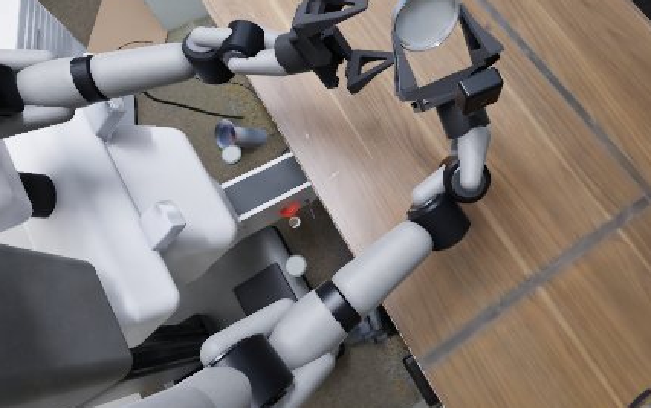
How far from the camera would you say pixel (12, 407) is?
~16.6 inches

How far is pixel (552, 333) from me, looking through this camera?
~24.1 inches

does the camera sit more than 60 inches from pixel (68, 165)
no

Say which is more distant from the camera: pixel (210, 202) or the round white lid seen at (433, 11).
pixel (210, 202)

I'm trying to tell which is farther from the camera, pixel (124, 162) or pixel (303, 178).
pixel (303, 178)

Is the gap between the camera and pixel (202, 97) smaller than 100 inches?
yes

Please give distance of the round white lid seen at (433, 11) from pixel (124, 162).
~24.9 inches

